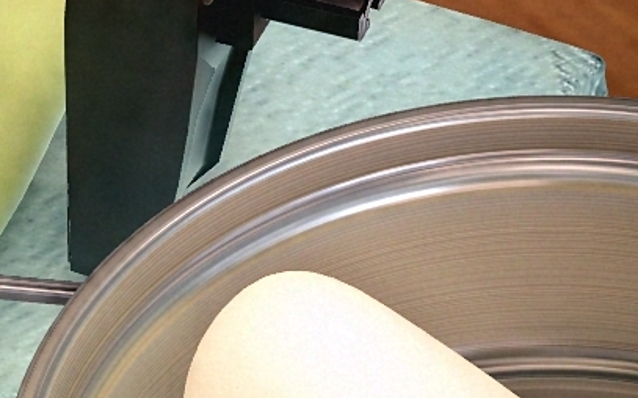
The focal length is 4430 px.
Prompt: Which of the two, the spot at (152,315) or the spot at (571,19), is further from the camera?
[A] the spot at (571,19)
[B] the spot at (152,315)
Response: [A] the spot at (571,19)

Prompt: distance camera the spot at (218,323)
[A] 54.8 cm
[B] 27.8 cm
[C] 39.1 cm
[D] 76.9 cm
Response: [C] 39.1 cm

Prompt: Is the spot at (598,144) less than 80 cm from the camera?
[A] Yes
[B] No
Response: [A] Yes

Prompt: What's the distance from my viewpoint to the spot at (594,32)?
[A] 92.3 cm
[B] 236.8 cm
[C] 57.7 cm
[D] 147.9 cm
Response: [C] 57.7 cm

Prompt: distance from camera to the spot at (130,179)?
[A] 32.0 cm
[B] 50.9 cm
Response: [B] 50.9 cm

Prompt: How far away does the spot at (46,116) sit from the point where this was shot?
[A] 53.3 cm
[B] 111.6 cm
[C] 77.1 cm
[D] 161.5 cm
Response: [A] 53.3 cm

